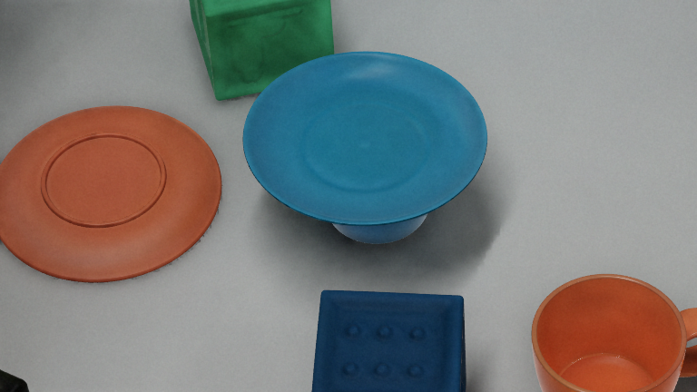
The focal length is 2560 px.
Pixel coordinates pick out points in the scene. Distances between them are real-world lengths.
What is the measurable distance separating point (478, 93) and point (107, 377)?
8.35 inches

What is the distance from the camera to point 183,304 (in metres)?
1.04

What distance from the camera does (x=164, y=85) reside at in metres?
1.12

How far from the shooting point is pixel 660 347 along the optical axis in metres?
0.99

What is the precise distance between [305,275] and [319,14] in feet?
0.39

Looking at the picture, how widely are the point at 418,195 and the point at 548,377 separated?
9.8cm

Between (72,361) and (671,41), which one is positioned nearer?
(72,361)

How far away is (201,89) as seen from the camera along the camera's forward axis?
1116 millimetres

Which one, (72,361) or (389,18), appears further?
(389,18)

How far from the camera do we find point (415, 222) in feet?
3.43

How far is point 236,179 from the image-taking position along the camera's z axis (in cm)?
108.1

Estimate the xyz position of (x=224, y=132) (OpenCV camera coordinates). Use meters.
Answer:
(-0.053, -0.027, 1.099)

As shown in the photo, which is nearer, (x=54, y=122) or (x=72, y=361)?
(x=72, y=361)

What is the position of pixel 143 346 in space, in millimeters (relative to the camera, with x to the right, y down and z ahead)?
(-82, 60, 1025)

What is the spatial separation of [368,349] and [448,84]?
141mm

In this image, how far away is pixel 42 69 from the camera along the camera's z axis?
1128mm

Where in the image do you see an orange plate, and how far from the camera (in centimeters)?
(146, 164), 107.7 centimeters

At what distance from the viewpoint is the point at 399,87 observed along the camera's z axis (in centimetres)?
105.1

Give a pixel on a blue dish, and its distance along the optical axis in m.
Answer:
(331, 156), 1.025 m
